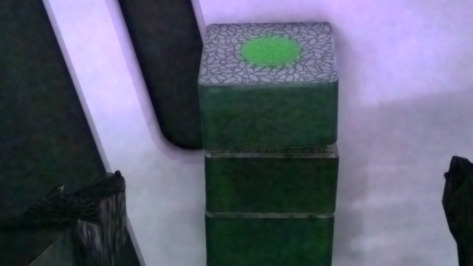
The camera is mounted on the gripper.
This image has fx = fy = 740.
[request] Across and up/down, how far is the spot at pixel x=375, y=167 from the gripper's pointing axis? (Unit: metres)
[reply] right: 0.033 m, down: 0.055 m
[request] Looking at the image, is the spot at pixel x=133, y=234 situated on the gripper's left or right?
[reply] left
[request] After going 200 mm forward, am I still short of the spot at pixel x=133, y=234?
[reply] no
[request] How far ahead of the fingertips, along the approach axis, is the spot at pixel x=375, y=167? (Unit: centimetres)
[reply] 8.1 cm
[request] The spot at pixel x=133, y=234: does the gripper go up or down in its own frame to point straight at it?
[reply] down
